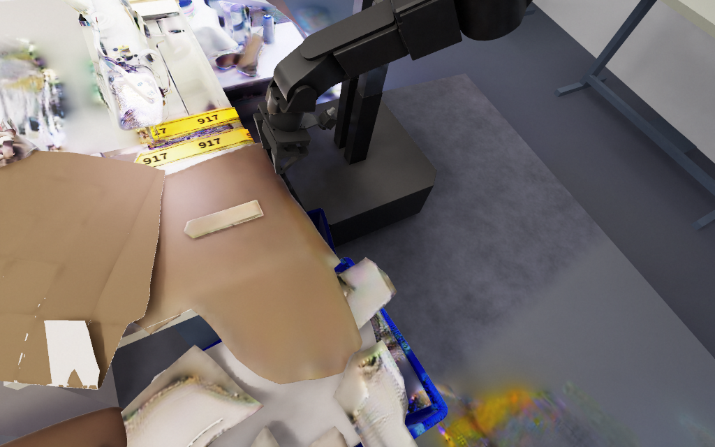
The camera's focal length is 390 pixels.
camera-nearest of the blue crate at pixel 425,417 and pixel 199,197	Pixel 199,197
depth reading for the long yellow strip at pixel 213,144	94.1 centimeters
distance from camera to pixel 373,277	94.0 centimeters
distant one of pixel 220,46, pixel 350,431	Pixel 220,46
